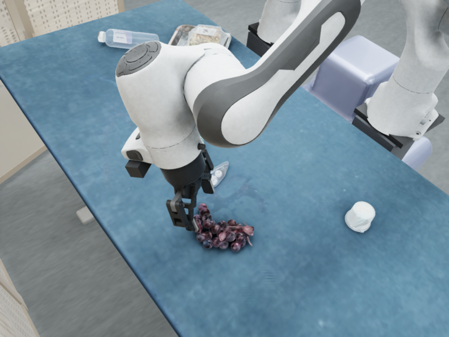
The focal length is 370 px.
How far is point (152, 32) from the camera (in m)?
1.26
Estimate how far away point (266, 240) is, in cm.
79.4
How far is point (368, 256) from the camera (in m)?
0.79
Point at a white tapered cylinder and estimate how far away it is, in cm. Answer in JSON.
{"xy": [362, 217], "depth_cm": 79.8}
